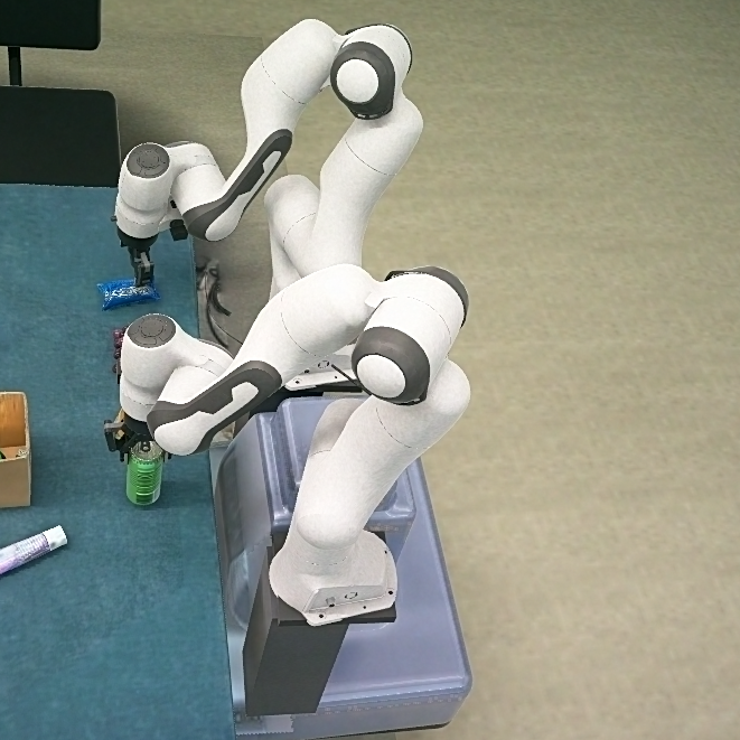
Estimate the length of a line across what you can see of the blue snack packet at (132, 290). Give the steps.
Physical span ≈ 10.3 cm
Endpoints: (105, 296), (154, 287)
Apparent span = √((154 - 105)² + (296 - 287)²) = 50 px
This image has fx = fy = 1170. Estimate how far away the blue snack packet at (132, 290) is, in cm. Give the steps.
Distance = focal length × physical span / apparent span = 1170 × 10.3 / 50 = 241.0 cm
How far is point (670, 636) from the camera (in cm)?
301.4
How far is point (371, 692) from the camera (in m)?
2.421
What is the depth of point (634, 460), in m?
3.344
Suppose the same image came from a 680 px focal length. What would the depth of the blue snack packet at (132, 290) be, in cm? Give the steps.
Distance = focal length × physical span / apparent span = 680 × 10.3 / 50 = 140.1 cm
